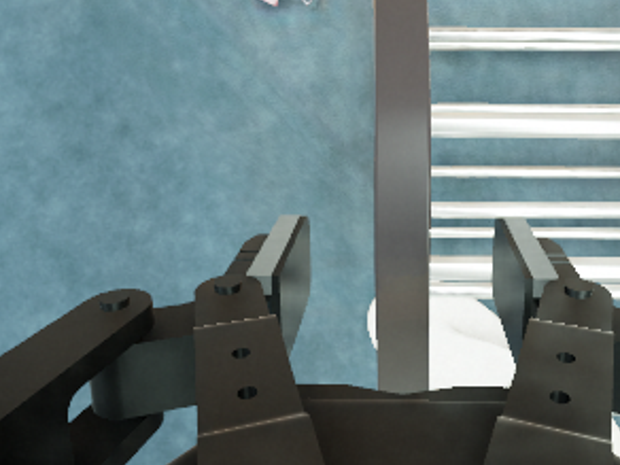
Under 11 centimeters from the camera, the spot at [219, 446]? Yes or no?
yes
Depth estimate for the spot at [62, 52], please.
In camera coordinates, the spot at [62, 52] has a depth of 63.2 centimeters.
From this vantage point, how far off is the spot at [323, 173]?
The spot at [323, 173] sits 61.6 centimeters from the camera.
Not the pixel distance, the real one: how far is the spot at [181, 323] from the spot at [62, 52]?
A string stretched from the spot at [181, 323] to the spot at [62, 52] would measure 59.3 centimeters.
Work out how far the spot at [221, 421] is from the camera's viewpoint.
The range from the camera to the spot at [221, 421] is 7.7 centimeters.
What's the length of the vector from the spot at [221, 421] to the spot at [30, 139]?
distance from the spot at [221, 421] to the spot at [30, 139] is roughly 64.4 centimeters
Need depth of the spot at [459, 325] from the camera.
From the viewpoint of this photo, the spot at [459, 325] is 60.6 centimeters away.
The spot at [459, 325] from the spot at [219, 446], distance?
The distance separating the spot at [459, 325] and the spot at [219, 446] is roughly 56.3 centimeters.
